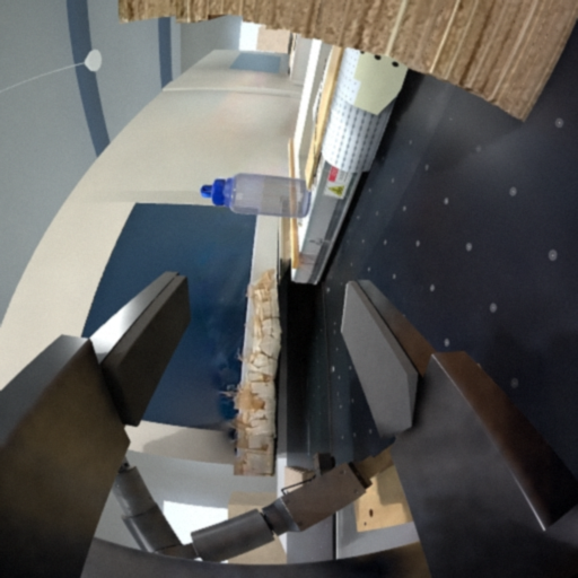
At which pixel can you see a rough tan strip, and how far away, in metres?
[248,458], 0.600 metres

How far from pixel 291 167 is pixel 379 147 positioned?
0.635 meters

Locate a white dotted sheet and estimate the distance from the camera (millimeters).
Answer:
(355, 125), 423 millimeters

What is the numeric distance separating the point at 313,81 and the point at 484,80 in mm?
780

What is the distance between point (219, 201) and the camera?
0.641 meters

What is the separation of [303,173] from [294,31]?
81.1cm

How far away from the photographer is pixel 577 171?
0.390ft

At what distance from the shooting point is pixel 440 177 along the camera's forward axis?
312 millimetres

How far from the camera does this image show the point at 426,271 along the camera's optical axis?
0.348m

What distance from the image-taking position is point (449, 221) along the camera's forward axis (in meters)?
0.297

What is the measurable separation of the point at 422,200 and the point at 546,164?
8.35 inches

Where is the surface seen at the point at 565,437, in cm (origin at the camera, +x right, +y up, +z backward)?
(20.0, -10.8, -11.5)

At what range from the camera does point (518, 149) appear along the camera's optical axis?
0.178m

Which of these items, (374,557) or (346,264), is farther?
(346,264)

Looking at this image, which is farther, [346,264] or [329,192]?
[346,264]

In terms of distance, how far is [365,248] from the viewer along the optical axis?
57.8 cm

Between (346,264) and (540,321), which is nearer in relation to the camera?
(540,321)

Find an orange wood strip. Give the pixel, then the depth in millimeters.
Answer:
[295, 246], 790 millimeters

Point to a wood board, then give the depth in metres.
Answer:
[325,110], 0.460 metres

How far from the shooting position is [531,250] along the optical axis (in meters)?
0.176

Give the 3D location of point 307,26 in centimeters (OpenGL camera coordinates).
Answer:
(1.3, 17.9, -13.5)

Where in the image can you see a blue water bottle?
(289, 198)
